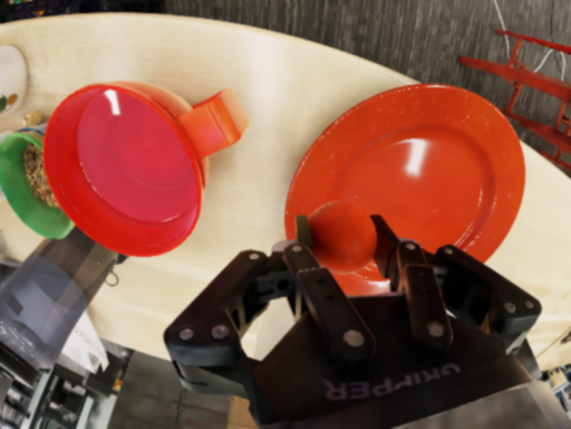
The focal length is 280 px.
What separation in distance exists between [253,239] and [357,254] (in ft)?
0.596

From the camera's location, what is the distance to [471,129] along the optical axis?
0.652 ft

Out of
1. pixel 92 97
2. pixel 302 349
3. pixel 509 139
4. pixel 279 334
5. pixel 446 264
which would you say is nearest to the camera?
pixel 302 349

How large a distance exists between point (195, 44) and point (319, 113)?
4.60 inches

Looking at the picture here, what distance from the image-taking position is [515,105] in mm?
1024

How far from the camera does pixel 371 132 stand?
20.8 cm

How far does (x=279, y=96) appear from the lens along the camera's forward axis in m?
0.214

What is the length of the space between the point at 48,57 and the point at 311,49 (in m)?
0.259

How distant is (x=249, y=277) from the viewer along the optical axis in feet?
0.347

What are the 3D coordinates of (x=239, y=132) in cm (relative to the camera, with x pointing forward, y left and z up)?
(16.7, 2.9, 5.0)

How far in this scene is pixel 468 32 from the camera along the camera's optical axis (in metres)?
0.876

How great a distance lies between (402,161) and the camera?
237mm

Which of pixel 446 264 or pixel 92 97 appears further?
pixel 92 97

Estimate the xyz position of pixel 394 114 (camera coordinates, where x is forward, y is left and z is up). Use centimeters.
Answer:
(19.7, -8.4, 7.7)

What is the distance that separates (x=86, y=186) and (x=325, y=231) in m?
0.215

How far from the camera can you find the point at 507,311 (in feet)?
0.243

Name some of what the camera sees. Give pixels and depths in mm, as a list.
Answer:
- stool (531, 79): 584 mm
- red container (146, 186): 217 mm

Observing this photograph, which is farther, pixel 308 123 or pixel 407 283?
pixel 308 123
